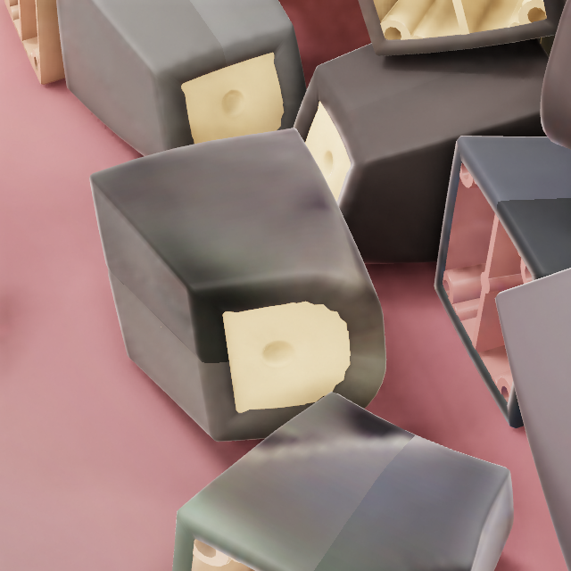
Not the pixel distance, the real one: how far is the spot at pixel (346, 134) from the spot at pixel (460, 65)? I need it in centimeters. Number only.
3.8

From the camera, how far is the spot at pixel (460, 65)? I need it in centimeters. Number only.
47.6

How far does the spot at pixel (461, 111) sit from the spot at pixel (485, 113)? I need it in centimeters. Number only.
0.7

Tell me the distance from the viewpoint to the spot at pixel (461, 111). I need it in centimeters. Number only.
46.3

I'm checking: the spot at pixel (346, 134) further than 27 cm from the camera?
yes

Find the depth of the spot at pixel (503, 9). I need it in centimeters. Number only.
47.2

